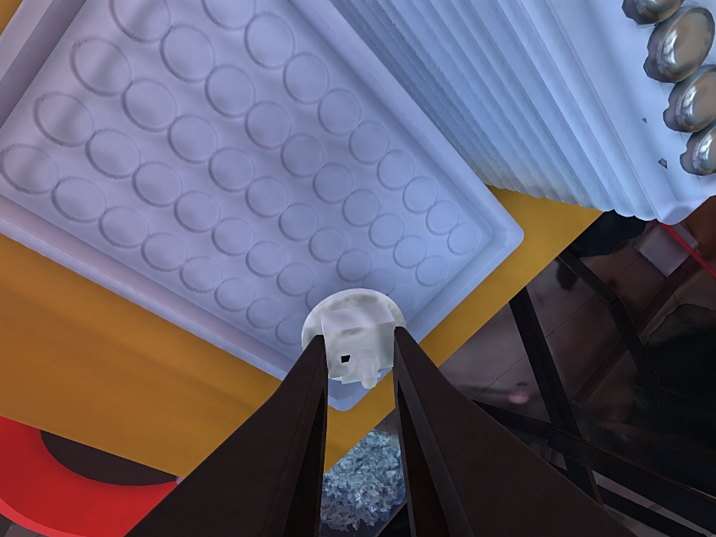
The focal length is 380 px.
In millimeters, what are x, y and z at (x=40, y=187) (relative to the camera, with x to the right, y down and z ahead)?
(-85, -22, 105)

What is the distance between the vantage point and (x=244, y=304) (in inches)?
5.23

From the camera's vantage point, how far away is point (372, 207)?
0.420 feet

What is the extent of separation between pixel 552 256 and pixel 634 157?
3.98 inches

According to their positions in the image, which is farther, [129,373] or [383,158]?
[129,373]

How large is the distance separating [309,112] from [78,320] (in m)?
0.109

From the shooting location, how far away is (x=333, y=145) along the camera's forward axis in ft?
0.380

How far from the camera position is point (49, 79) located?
0.094 m

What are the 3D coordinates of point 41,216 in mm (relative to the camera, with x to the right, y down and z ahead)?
(-87, -14, 107)

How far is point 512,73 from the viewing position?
81 mm

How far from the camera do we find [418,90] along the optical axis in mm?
116

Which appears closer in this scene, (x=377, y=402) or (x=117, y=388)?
(x=117, y=388)

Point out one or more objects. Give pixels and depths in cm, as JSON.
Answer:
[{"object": "white disc assembly", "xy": [339, 315], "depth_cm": 10.8}]

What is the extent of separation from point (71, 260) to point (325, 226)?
0.072m

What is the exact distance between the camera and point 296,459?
6.7 centimetres

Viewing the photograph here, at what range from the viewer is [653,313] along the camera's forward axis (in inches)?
36.37

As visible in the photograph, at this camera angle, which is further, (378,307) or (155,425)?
(155,425)
